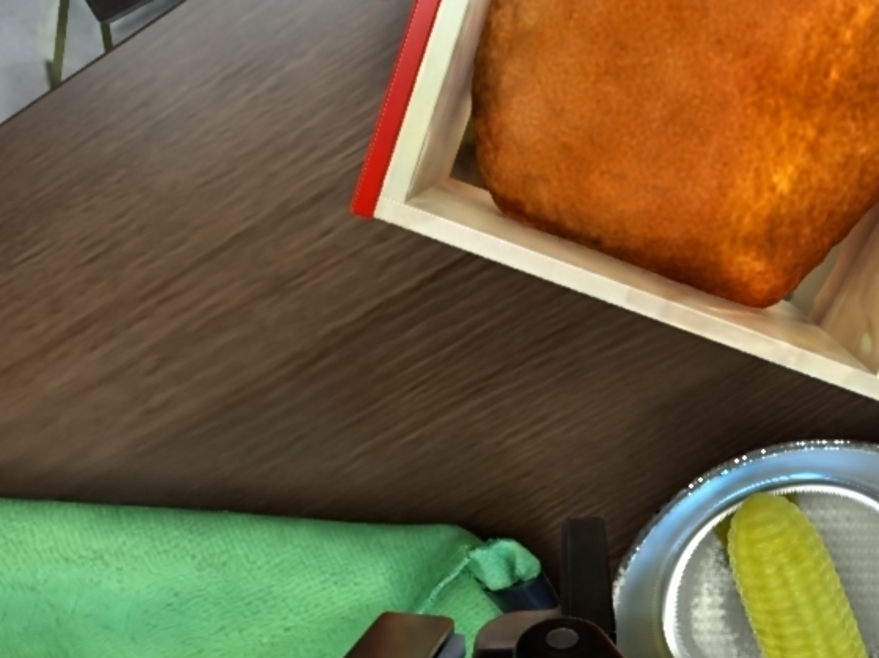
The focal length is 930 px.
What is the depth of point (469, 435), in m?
0.31
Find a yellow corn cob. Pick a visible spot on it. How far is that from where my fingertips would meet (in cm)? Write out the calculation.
Where the fingertips would meet: at (746, 554), depth ≈ 16.6 cm
Yellow corn cob: at (807, 646), depth ≈ 29.2 cm
Forward = object depth - fingertip depth = 29.2 - 16.6 = 12.6 cm
Right of the fingertips ≈ 4.4 cm
Down from the fingertips ≈ 5.6 cm
Total distance = √(forward² + right² + down²) = √(12.6² + 4.4² + 5.6²) = 14.5 cm
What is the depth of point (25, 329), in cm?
30.2
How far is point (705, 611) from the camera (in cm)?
32.5
